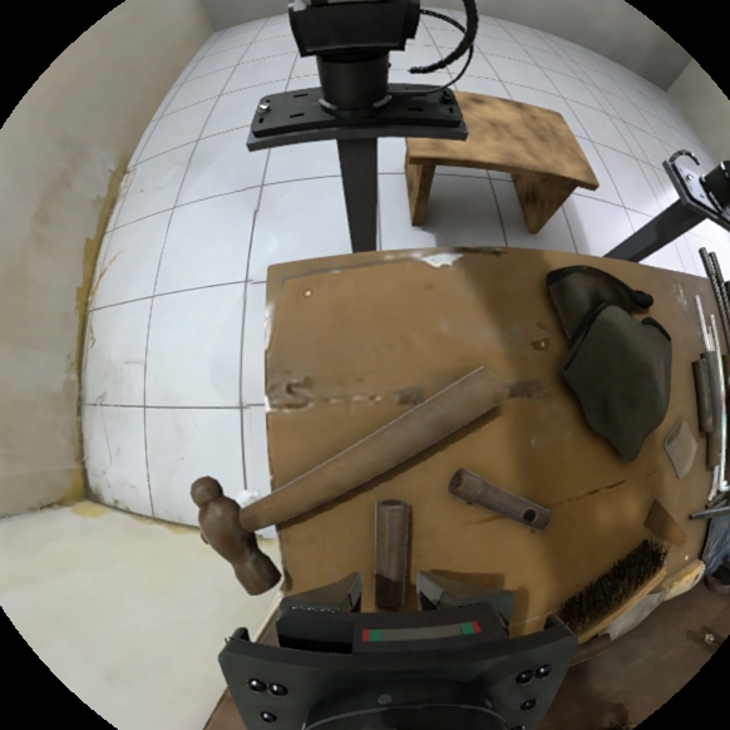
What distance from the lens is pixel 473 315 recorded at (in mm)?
190

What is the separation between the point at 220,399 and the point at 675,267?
149.6cm

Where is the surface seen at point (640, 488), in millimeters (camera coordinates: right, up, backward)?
(228, -103, -165)

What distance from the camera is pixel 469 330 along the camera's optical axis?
7.44 inches

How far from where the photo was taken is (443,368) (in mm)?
186

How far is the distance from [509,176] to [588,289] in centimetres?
75.7

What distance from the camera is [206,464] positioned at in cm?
61.6

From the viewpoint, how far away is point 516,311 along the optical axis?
7.47 inches

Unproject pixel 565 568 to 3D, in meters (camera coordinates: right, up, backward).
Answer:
(0.151, -0.155, -0.160)

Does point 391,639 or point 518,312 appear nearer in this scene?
point 391,639

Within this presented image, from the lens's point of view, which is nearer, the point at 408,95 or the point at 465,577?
the point at 465,577

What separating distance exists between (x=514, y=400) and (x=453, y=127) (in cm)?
24.8

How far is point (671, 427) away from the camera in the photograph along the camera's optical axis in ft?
0.559

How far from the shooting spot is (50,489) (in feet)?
1.573

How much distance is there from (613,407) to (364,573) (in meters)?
0.205

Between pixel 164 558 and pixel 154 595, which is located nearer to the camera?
pixel 154 595

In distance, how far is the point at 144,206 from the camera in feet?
2.418
